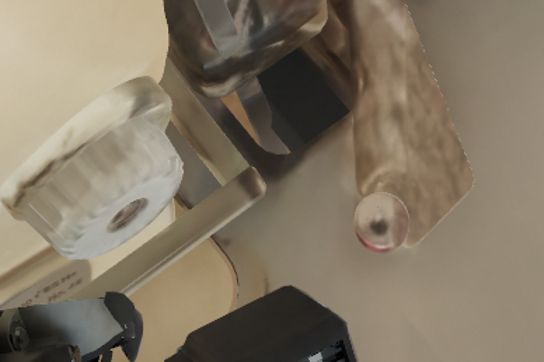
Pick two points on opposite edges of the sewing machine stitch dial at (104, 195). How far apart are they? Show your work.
True size ≈ 4.2 cm
Opposite edges: (47, 242), (170, 143)
Size in the image = sqrt((170 - 47)^2 + (242 - 143)^2) = 158 px
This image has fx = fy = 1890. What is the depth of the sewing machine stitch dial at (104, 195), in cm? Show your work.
Depth = focal length * true size / size in the image = 1890 * 4.2 / 158 = 50.2 cm
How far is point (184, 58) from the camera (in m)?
0.62
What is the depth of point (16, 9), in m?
0.45
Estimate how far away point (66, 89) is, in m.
0.48
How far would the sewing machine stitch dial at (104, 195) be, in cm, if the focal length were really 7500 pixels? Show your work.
Depth = focal length * true size / size in the image = 7500 * 4.2 / 158 = 199.4 cm
